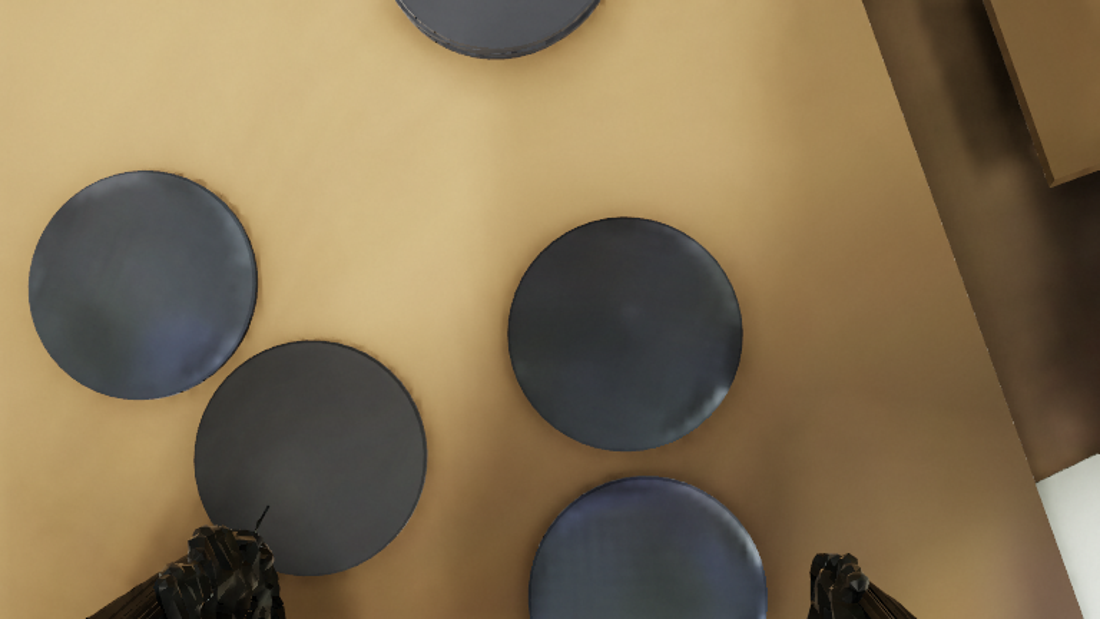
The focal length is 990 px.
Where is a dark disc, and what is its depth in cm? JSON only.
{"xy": [176, 272], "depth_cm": 17.2}
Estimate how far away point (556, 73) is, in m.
0.17
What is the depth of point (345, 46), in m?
0.18
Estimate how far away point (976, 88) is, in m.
0.18
